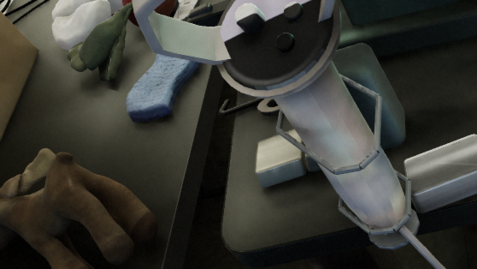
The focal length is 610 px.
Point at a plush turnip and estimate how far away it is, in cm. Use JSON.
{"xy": [108, 48], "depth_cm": 82.0}
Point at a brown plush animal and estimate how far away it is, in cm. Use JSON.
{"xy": [90, 206], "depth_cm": 55.7}
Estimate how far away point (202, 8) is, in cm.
45.7
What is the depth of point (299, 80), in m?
0.268
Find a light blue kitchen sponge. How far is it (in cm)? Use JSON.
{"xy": [169, 70], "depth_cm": 74.5}
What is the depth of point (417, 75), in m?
0.388
